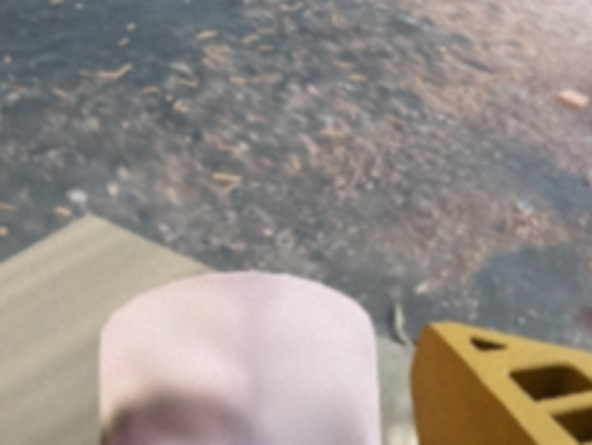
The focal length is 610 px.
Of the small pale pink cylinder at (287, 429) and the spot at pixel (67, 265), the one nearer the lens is the small pale pink cylinder at (287, 429).
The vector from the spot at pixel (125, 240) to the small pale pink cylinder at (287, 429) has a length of 12cm.
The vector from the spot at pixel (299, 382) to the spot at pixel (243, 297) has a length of 2cm.
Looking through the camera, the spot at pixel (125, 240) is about 19cm away.
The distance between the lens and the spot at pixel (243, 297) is 11cm.
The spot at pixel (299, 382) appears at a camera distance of 10cm.
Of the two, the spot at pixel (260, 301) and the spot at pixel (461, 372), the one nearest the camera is the spot at pixel (461, 372).
